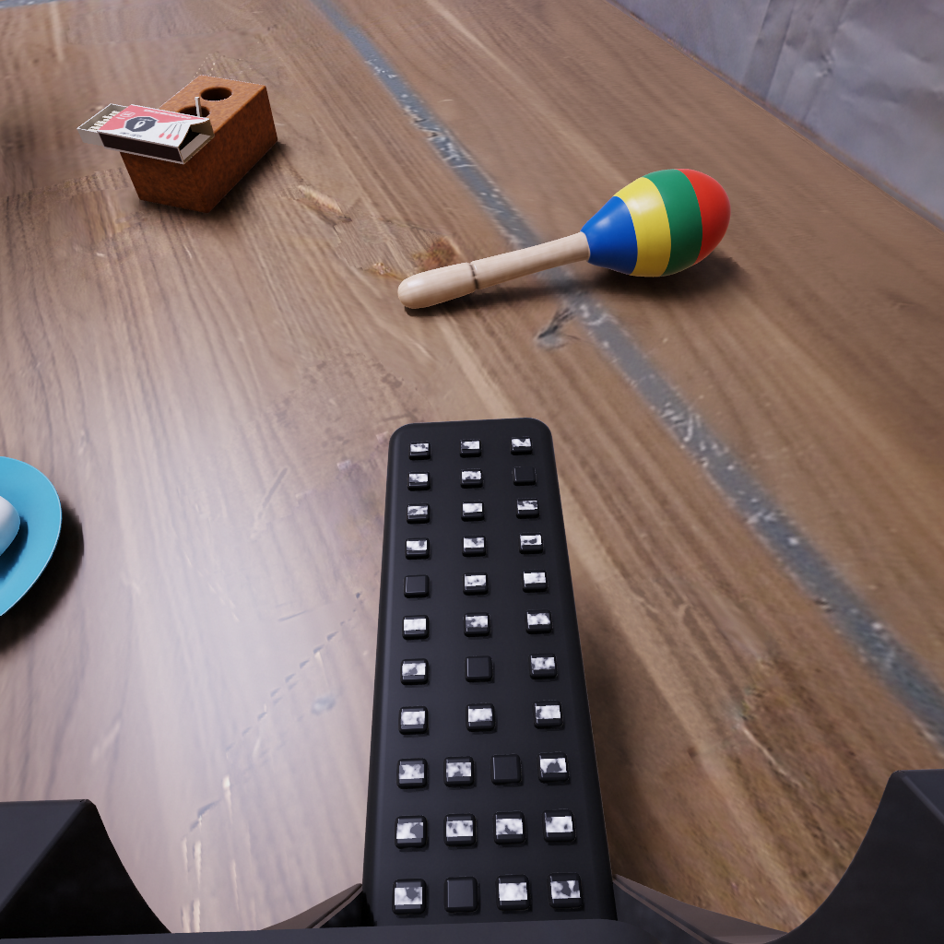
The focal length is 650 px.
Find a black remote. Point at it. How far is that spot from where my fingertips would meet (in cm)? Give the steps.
Where the fingertips would meet: pixel (482, 897), depth ~ 14.1 cm
Black remote: pixel (481, 841), depth ~ 13.6 cm
Forward = object depth - fingertip depth = 13.6 - 14.1 = -0.5 cm
Right of the fingertips ~ 0.0 cm
Down from the fingertips ~ -1.5 cm
Straight-line distance = sqrt(forward**2 + right**2 + down**2) = sqrt((-0.5)**2 + 0.0**2 + (-1.5)**2) = 1.6 cm
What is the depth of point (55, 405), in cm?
32.6
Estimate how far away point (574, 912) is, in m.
0.128
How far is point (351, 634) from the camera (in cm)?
25.7
